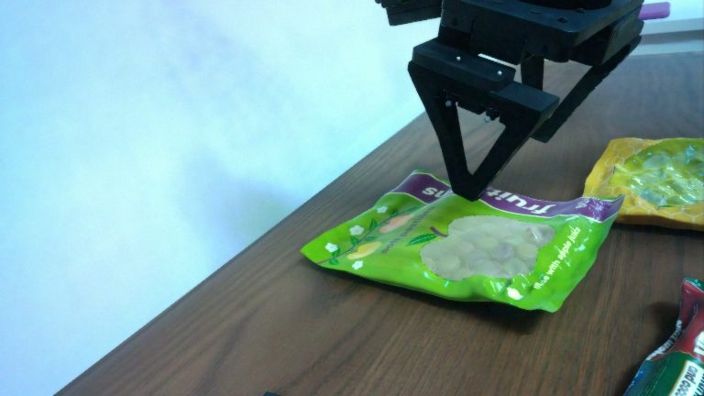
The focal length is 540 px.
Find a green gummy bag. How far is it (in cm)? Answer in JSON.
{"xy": [401, 233], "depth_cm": 37.6}
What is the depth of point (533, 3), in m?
0.246
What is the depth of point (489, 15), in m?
0.238
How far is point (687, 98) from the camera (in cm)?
60.3
